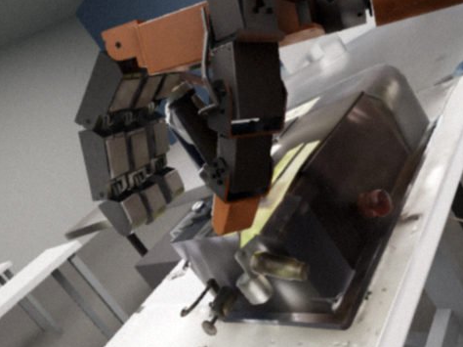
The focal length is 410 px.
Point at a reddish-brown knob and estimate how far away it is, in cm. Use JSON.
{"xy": [377, 200], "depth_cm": 49.6}
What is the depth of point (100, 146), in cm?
34.1
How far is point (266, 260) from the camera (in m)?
0.44
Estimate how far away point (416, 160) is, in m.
0.64
